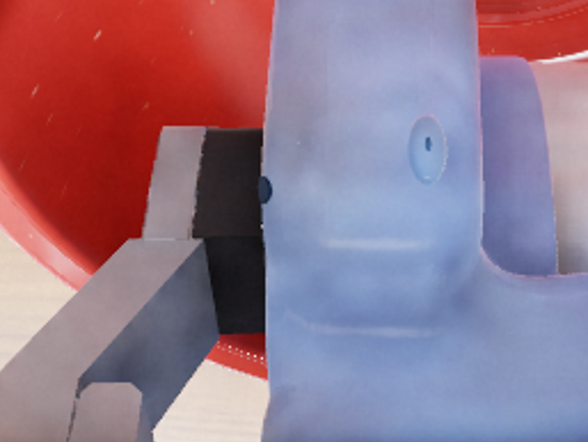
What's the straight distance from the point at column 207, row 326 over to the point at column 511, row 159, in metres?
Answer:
Estimated: 0.038 m.
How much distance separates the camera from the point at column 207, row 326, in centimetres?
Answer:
The point at column 207, row 326 sits about 12.5 cm away.
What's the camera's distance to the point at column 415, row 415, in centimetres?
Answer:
Depth: 9.6 cm.
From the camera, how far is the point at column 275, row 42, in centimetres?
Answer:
About 9.6 cm from the camera.
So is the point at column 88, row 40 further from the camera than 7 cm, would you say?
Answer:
Yes
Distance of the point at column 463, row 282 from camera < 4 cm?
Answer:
No
